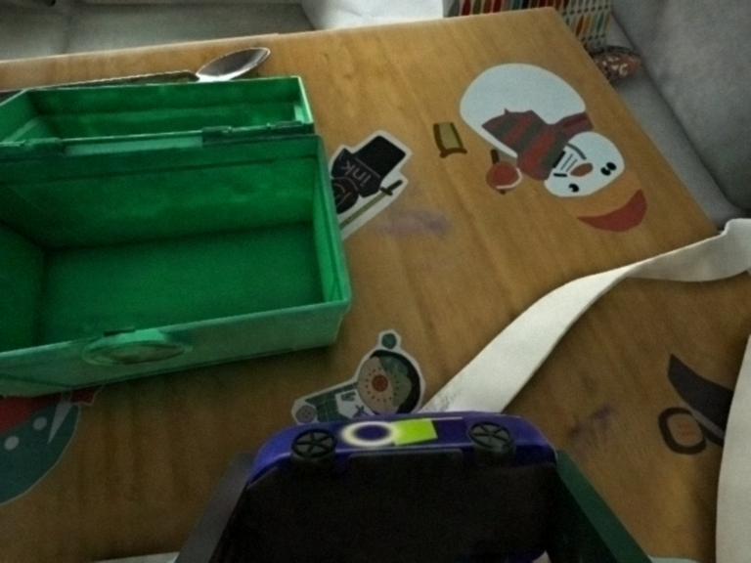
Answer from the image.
Operator: Whether the green box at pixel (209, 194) is to the gripper's right. Return JSON.
Robot: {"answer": false}
Operator: What advance is still needed to bring the fingertips level with the white tote bag at pixel (728, 259) (centimeters)? A rough figure will do. Return JSON.
Robot: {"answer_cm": 12}
Operator: My hand camera: how far up or down to the white tote bag at pixel (728, 259) from my aim (centimeters)? A rough figure will do. Return JSON. Count down as positive.
Robot: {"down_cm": -4}
Operator: Can you see if the white tote bag at pixel (728, 259) is left of the fingertips? Return JSON.
Robot: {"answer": false}
